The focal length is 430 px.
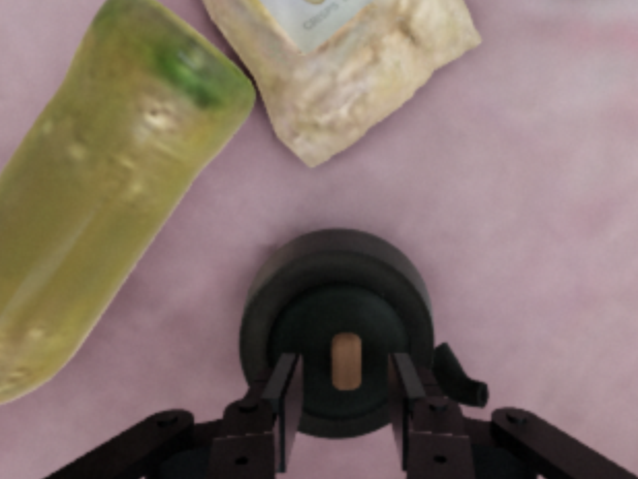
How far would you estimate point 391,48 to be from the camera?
189 millimetres

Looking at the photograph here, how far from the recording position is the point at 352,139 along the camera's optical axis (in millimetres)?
212

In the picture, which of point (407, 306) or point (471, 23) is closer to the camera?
point (407, 306)

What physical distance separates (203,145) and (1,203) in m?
0.077

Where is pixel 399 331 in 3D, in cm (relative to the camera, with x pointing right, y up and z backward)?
(3.5, -3.8, -17.1)

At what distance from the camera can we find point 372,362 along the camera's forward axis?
170mm

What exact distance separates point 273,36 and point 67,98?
0.293 ft

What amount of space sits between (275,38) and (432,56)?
0.245ft

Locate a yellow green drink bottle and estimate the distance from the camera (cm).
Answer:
[83, 215], 17.4 cm

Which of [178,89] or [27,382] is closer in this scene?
[178,89]

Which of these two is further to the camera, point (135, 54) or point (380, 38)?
point (380, 38)

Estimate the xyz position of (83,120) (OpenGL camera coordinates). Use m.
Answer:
(-0.084, 0.043, -0.167)

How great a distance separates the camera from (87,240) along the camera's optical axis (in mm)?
178

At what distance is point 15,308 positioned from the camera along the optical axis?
178mm

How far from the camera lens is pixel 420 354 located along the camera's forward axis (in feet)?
0.578

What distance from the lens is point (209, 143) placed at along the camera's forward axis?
0.185 m

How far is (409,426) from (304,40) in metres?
0.165

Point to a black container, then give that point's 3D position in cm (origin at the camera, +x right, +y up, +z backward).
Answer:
(302,259), at (-0.4, -0.8, -17.8)

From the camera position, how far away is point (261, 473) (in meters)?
0.075
